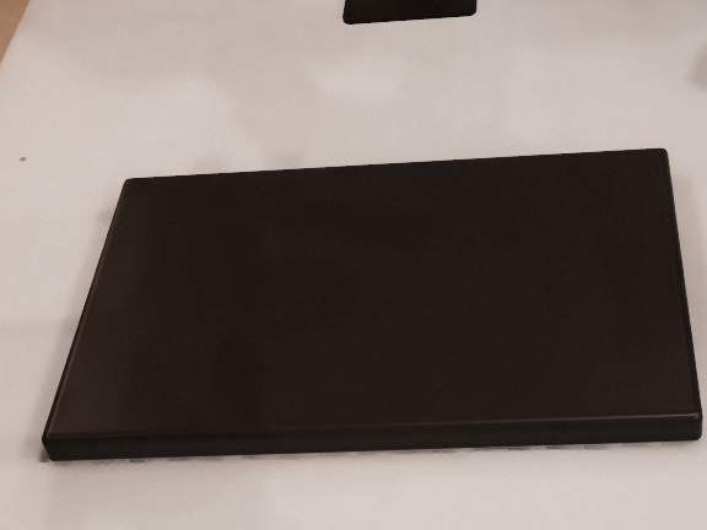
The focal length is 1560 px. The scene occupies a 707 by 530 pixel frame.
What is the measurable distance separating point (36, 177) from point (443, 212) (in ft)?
1.07

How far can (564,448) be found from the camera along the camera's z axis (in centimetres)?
88.0

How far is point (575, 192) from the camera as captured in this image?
102.7 centimetres

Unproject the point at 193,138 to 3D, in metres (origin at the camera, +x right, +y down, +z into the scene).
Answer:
(-0.120, -0.096, 1.175)

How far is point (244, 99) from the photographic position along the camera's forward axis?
3.960 ft

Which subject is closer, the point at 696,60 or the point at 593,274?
the point at 593,274

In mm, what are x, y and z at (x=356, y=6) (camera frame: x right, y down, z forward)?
(3, -213, 1289)

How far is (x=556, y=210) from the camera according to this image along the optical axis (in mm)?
1014

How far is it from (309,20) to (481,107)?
0.671 ft

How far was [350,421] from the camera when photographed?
0.89 metres

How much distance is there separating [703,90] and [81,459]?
0.53 metres

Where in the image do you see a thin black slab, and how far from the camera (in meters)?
(581,260), 0.971 meters

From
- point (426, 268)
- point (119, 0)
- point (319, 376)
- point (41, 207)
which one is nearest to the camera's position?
point (319, 376)

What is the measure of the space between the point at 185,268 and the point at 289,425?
0.558ft

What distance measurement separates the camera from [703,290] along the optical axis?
969 millimetres

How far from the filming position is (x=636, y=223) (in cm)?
99.3

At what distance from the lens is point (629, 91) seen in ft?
3.77

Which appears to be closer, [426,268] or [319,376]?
[319,376]
